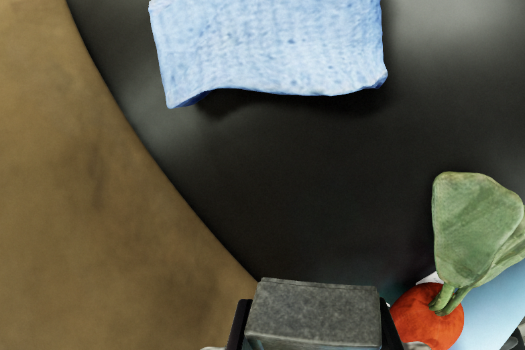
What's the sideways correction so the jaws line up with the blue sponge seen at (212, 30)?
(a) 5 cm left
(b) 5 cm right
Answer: (a) 5 cm left
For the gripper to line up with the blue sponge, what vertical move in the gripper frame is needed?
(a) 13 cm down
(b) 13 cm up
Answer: (b) 13 cm up
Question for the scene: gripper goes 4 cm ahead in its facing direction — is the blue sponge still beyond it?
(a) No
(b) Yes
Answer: (a) No
